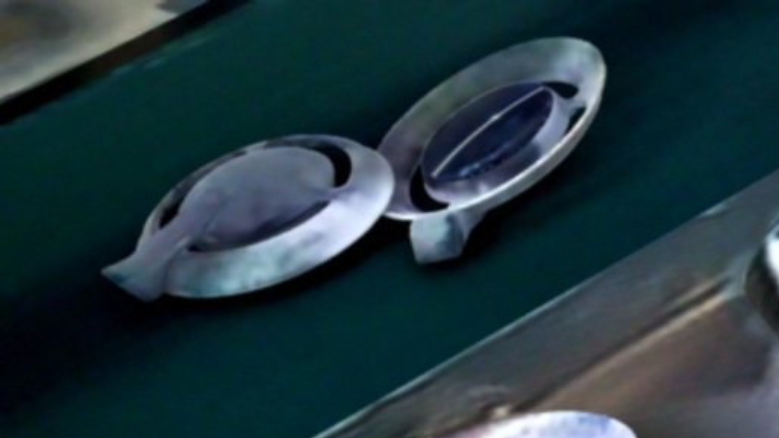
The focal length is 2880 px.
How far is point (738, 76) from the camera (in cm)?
148.0
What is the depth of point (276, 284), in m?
1.404
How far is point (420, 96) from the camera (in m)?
1.527
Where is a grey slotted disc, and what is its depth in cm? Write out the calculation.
Position in the image: (235, 203)
Endpoints: (110, 279), (386, 161)
Size in the image = sqrt((386 - 110)^2 + (279 - 161)^2) = 300 px
Physical size: about 14.9 cm
Depth = focal length * physical size / size in the image = 2880 * 14.9 / 300 = 143.0 cm
